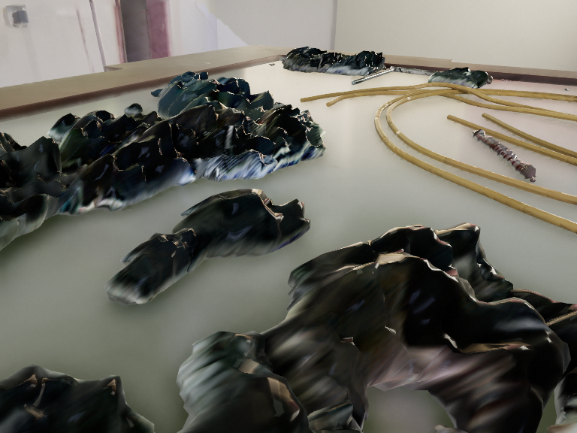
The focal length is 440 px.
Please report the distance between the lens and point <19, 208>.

The camera is separated from point <19, 208> by 12.6 cm.

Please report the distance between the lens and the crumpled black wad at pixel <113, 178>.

The camera is separated from the crumpled black wad at pixel <113, 178> by 14.4 cm.

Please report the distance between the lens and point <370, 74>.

The camera is separated from point <370, 74> by 43.5 cm.

